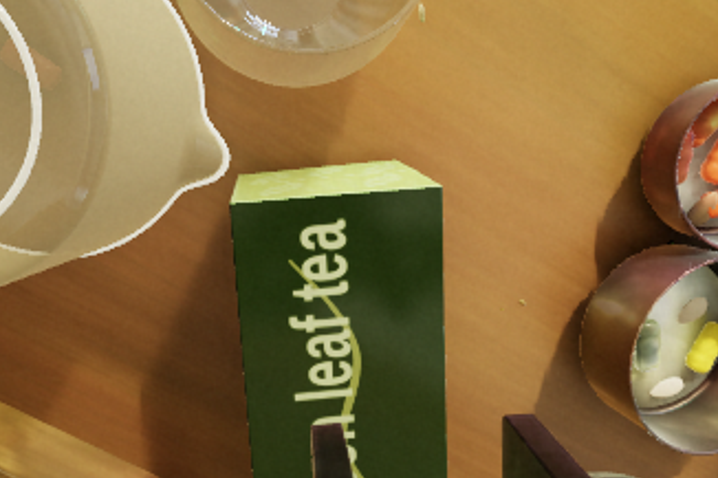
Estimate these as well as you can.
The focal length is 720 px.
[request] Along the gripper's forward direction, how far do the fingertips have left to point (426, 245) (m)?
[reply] 0.071
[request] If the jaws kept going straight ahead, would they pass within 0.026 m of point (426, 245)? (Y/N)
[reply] N
